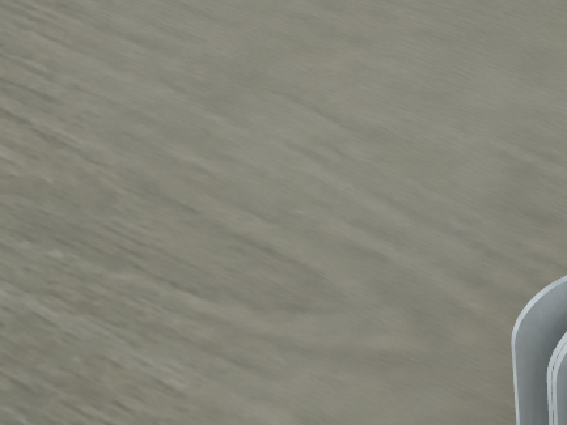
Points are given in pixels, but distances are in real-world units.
Measure the spot at [159, 107] to the spot at [121, 229], straight line.
about 1.7 in
What's the camera depth reading for the spot at [503, 383]?
about 16.8 in
distance camera the spot at [159, 107]
about 19.8 in
What's the depth to the spot at [496, 348]?
about 17.1 in
